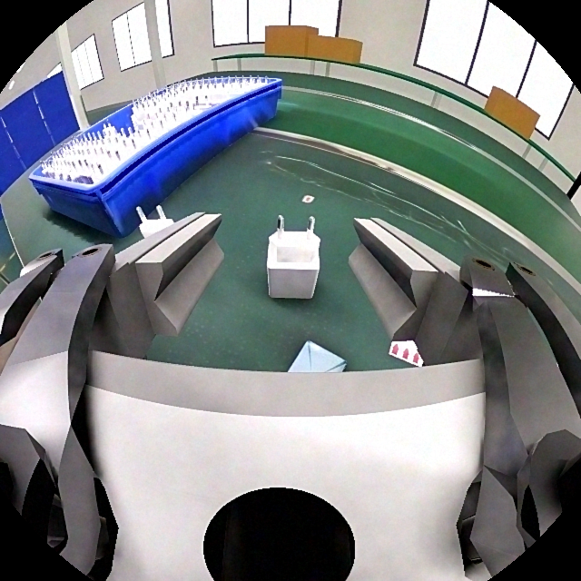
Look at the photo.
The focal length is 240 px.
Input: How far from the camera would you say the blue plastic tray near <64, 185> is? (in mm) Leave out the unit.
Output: 175
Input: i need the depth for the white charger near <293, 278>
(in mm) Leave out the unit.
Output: 179
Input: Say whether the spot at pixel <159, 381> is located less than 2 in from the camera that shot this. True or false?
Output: True
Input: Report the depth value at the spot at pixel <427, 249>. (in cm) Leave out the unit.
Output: 6.3
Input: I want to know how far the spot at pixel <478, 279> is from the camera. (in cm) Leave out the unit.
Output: 3.5
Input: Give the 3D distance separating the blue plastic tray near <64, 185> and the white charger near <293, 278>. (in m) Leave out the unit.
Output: 0.291
